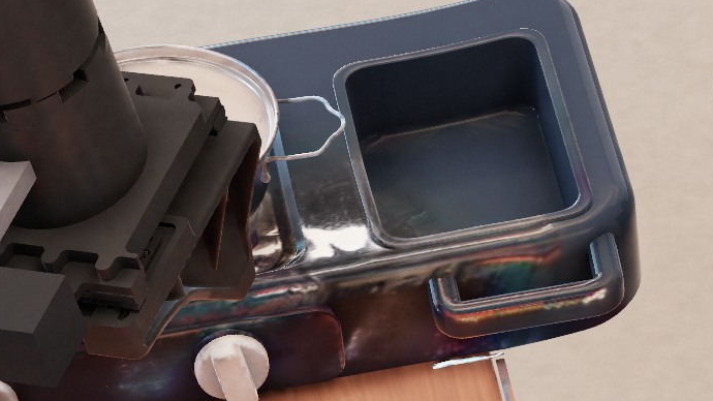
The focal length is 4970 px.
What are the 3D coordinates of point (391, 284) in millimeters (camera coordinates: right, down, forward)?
(12, 30, 1787)

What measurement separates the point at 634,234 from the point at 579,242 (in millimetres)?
32

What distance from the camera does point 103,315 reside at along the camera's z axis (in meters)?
1.596

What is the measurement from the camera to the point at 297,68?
1.885 metres

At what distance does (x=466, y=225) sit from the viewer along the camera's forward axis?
1.850 meters

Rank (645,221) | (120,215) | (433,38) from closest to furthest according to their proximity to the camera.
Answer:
(120,215), (433,38), (645,221)

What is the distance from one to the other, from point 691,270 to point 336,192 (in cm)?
115.8

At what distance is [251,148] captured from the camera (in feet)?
5.442

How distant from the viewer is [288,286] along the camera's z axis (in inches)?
70.31

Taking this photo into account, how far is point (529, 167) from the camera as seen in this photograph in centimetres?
187.3

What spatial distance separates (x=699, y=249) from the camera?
117.16 inches

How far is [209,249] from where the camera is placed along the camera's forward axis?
167.2 cm

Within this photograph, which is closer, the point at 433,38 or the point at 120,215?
the point at 120,215

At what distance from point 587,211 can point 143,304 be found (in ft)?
0.840

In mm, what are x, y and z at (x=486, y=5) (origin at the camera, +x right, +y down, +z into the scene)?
(50, -75, 1903)

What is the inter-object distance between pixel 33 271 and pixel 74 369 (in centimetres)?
24.0

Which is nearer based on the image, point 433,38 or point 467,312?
point 467,312

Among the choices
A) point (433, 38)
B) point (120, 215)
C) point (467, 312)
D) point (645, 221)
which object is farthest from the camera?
point (645, 221)

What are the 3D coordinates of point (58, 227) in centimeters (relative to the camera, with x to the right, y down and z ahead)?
(-9.6, 0.9, 160.6)

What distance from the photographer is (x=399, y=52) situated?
6.188 feet

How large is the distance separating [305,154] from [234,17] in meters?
1.419

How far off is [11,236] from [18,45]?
8.2cm

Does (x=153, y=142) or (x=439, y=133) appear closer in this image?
(x=153, y=142)
